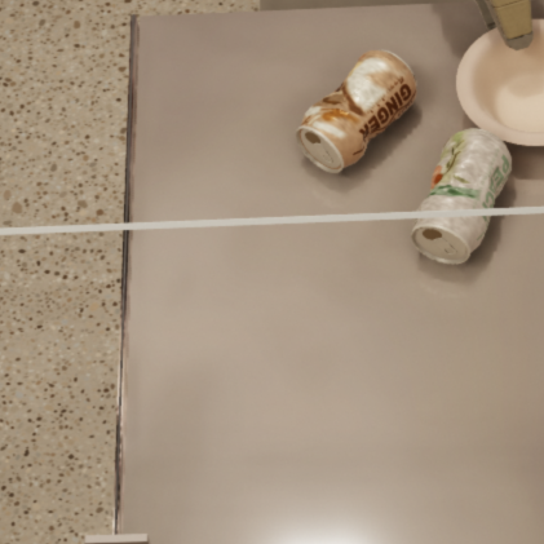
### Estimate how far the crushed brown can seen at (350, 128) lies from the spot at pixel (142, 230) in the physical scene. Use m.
Best guess: 0.21 m.

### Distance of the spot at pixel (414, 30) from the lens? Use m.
Its depth is about 2.35 m.

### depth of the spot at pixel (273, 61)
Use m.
It's roughly 2.34 m from the lens.

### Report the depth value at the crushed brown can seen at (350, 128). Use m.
I'd say 2.23 m.

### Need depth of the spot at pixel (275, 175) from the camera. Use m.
I'd estimate 2.27 m.

